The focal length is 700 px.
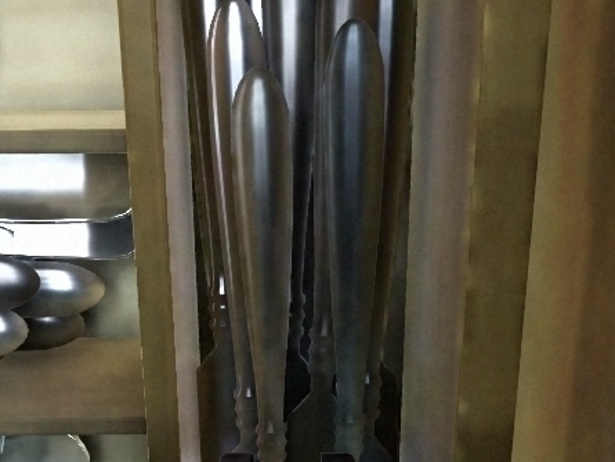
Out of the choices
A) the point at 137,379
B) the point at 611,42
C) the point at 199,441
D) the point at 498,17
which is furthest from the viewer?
the point at 199,441

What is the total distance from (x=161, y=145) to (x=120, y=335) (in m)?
0.09

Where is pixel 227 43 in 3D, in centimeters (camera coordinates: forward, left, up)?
(16.7, 1.9, 4.5)

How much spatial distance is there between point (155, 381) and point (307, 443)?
6.0 cm

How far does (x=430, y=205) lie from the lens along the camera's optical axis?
0.17 metres

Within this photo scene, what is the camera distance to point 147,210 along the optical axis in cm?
14.2

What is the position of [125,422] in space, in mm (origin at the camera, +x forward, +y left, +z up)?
(162, 43, -45)

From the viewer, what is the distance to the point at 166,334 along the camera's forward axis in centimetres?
15.0

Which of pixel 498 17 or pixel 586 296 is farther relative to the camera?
pixel 586 296

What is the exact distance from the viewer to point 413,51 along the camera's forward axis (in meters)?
0.19

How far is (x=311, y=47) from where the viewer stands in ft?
0.56

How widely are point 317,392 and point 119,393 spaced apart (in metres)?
0.05

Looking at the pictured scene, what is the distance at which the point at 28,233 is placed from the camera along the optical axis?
0.18 metres

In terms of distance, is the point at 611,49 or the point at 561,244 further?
the point at 561,244

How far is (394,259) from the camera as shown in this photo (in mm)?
197

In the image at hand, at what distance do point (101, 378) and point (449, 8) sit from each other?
0.12m

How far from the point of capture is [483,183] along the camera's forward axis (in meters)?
0.14

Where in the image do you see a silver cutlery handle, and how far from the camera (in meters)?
(270,267), 0.176 meters
